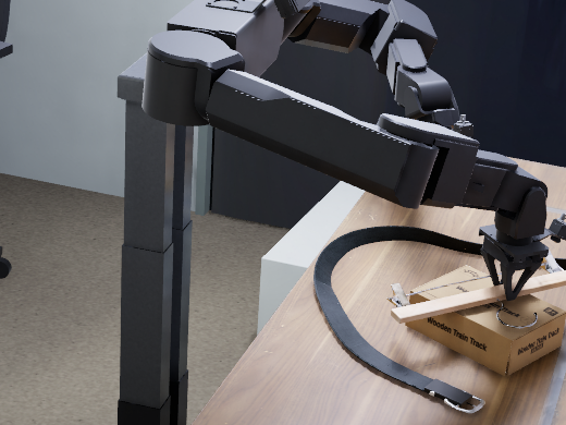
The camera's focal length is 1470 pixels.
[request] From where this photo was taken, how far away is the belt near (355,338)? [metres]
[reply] 2.27 m
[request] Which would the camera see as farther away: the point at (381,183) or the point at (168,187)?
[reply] the point at (168,187)
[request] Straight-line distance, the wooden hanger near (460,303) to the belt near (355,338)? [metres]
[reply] 0.17 m
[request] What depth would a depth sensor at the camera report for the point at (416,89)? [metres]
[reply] 2.48 m
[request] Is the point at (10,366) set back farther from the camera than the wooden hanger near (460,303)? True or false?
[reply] true
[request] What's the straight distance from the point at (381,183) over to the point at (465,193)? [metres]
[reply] 0.19 m
